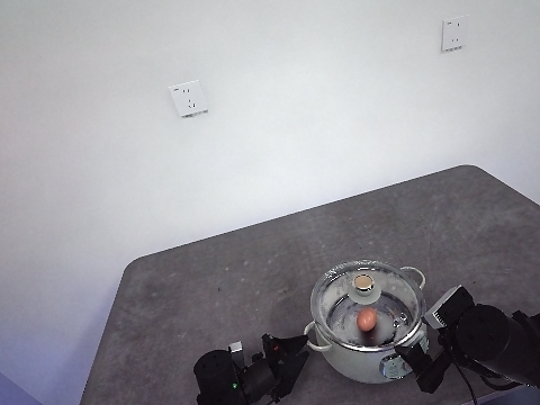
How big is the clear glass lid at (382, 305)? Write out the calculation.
Actual span ~ 23.2 cm
Endpoints: (310, 305), (423, 305)
Span in the image = 423 - 310 = 113 px
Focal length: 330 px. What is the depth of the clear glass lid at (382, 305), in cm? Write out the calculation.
Depth = focal length * actual span / span in the image = 330 * 23.2 / 113 = 67.8 cm
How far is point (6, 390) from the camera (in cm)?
132.6
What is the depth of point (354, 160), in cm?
119.7
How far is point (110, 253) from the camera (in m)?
1.161
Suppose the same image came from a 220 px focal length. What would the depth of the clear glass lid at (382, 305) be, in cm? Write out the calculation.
Depth = focal length * actual span / span in the image = 220 * 23.2 / 113 = 45.2 cm
